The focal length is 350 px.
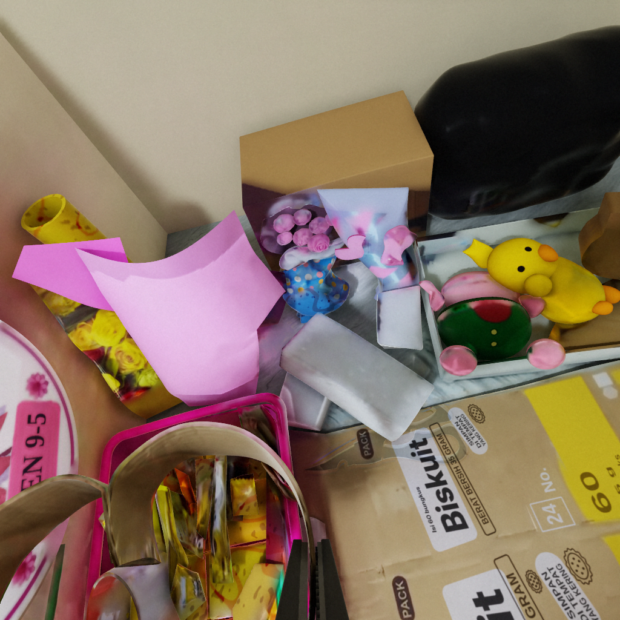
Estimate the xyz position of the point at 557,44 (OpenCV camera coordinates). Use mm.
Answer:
(295, -316, 422)

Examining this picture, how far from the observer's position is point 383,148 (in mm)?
452

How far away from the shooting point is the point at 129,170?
23.07 inches

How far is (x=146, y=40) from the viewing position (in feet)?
1.43

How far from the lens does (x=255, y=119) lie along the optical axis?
1.765 feet

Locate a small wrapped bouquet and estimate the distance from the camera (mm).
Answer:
(293,227), 474 mm

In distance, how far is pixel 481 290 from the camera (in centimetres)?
43.8

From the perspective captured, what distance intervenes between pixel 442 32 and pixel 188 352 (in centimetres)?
51.9

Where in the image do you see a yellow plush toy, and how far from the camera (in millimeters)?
(554, 279), 406 millimeters

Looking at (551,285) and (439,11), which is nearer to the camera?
(551,285)

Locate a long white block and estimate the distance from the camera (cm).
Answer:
(368,376), 41.6 cm

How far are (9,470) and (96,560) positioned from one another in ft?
0.46

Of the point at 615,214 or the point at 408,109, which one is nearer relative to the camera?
the point at 615,214

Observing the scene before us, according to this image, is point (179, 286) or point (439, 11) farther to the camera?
point (439, 11)

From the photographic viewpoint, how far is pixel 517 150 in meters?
0.44

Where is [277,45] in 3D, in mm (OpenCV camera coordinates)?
(-43, -342, 458)

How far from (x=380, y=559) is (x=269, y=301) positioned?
30.8 centimetres

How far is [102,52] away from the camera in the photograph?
0.44 meters

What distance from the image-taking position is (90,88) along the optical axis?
1.560 ft

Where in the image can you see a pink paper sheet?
(168, 310)

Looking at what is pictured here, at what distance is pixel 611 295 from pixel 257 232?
43.6 centimetres
